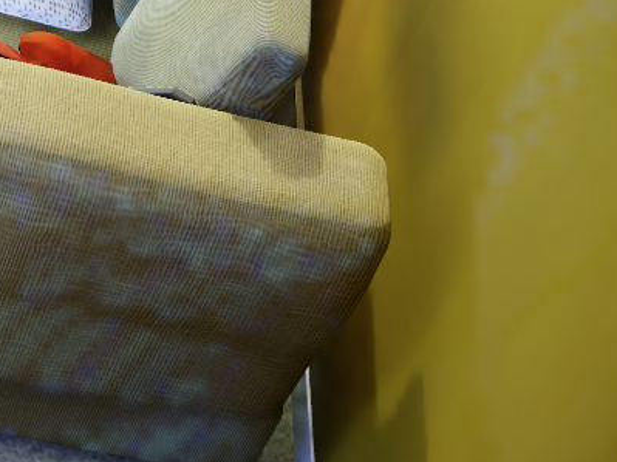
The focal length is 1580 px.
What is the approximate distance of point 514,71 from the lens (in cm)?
233.1

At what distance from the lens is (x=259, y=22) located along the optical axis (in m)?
2.306

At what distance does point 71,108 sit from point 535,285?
68.4 centimetres

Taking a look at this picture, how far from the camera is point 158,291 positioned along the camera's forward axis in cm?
232.3

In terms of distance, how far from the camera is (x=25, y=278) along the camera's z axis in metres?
2.296

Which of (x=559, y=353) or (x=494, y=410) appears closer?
(x=559, y=353)

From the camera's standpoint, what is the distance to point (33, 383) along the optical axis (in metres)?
2.534

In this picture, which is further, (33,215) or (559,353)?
(33,215)

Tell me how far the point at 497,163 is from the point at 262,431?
0.652 metres

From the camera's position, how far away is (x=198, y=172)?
7.323 ft

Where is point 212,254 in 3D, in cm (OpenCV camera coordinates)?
(-13.7, 3.3, 226.8)

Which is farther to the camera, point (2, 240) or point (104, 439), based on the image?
point (104, 439)

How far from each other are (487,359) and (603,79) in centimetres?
42.1

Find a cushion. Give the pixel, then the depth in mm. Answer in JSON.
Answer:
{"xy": [184, 37], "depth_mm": 2454}

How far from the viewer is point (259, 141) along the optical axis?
7.582 feet

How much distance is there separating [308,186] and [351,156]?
103 mm

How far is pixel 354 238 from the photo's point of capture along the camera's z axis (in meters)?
2.285

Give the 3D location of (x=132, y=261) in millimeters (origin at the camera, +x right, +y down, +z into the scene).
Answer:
(-254, 45, 2271)
